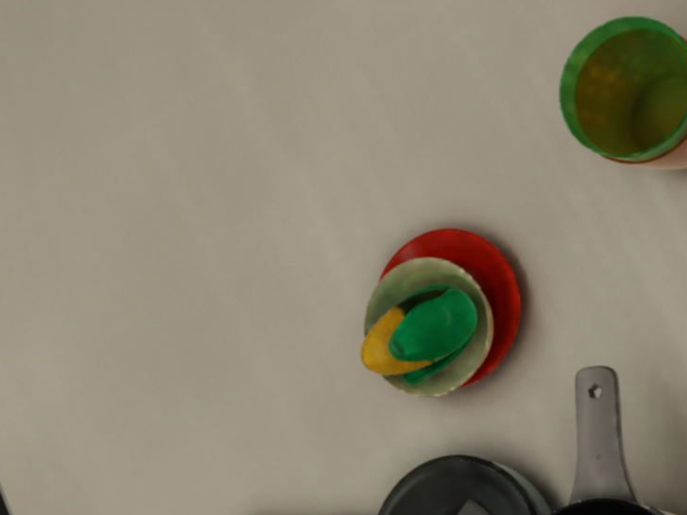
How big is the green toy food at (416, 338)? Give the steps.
True size ≈ 7.0 cm
Opposite edges: (374, 371), (469, 298)
Apparent size = √((469 − 374)² + (371 − 298)²) = 120 px
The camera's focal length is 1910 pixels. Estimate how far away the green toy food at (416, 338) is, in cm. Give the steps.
Distance from the camera = focal length × true size ÷ apparent size = 1910 × 7.0 ÷ 120 = 111.4 cm
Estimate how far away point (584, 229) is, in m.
1.13
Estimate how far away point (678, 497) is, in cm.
108.1
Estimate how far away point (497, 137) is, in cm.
116.1
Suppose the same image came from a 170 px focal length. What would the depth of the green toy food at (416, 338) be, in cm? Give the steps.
Distance from the camera = focal length × true size ÷ apparent size = 170 × 7.0 ÷ 120 = 9.9 cm
